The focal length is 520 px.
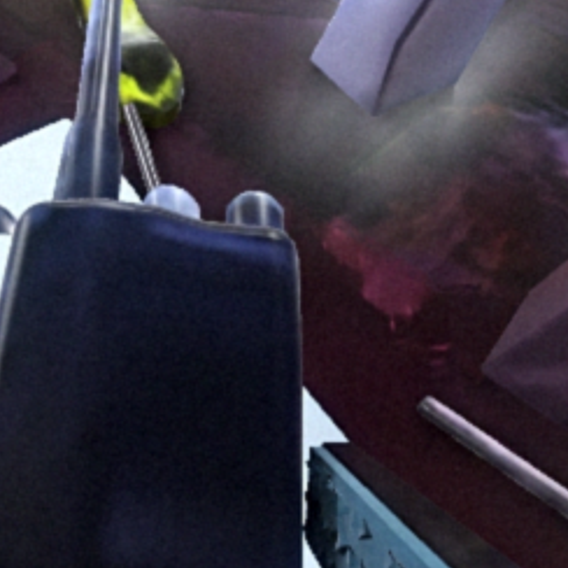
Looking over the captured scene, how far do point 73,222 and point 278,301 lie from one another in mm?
38

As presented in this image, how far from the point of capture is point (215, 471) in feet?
0.236

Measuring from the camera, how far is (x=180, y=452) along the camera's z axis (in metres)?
0.071

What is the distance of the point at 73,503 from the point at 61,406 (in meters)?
0.014

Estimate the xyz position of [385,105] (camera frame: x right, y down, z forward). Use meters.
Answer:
(0.054, -0.101, 0.344)

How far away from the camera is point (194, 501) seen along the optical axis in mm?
69

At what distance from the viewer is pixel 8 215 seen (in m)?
0.119

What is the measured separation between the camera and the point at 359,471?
79 mm

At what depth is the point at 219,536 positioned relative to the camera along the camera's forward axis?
0.222ft

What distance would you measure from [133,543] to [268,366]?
1.31 inches

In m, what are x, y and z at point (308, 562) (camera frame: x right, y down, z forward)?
(0.009, 0.111, 0.199)

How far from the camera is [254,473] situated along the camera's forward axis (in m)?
0.074

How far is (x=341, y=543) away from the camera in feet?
0.243
